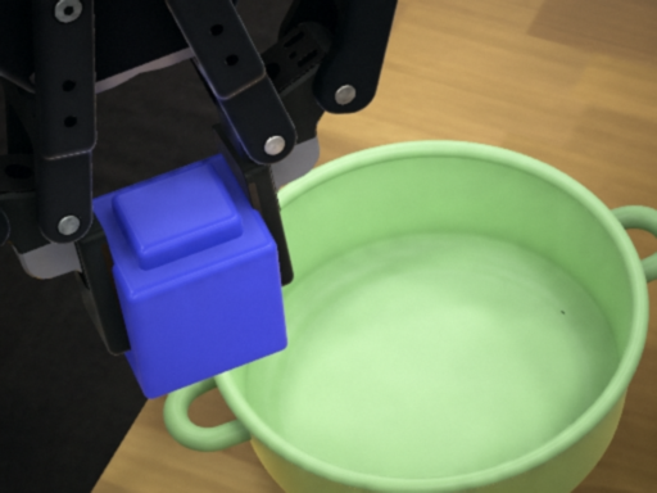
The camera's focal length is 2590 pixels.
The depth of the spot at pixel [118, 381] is 191.6 cm.
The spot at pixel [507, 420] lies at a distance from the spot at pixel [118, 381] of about 100.5 cm.
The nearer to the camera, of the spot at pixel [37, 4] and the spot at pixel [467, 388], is the spot at pixel [37, 4].
